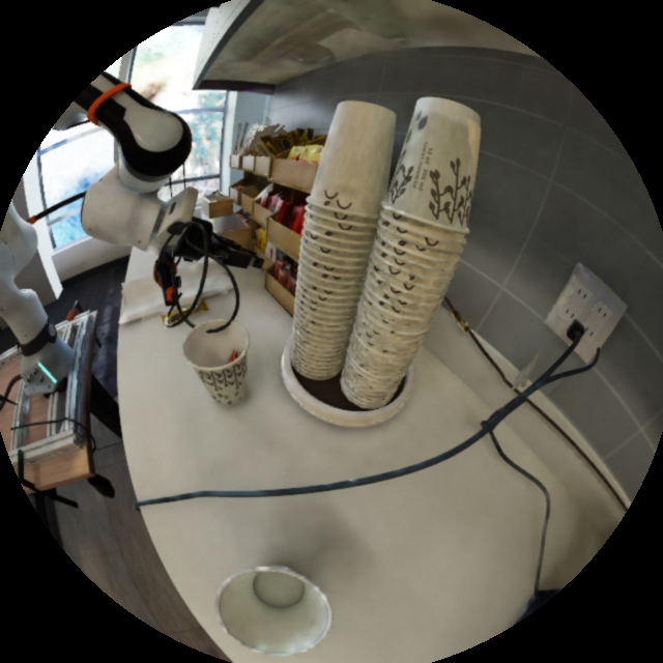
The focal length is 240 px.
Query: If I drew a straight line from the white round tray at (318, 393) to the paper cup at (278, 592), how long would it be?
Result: 28.6 cm
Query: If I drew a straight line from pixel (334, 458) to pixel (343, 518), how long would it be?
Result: 8.7 cm
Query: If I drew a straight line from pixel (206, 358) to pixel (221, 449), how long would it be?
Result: 13.2 cm
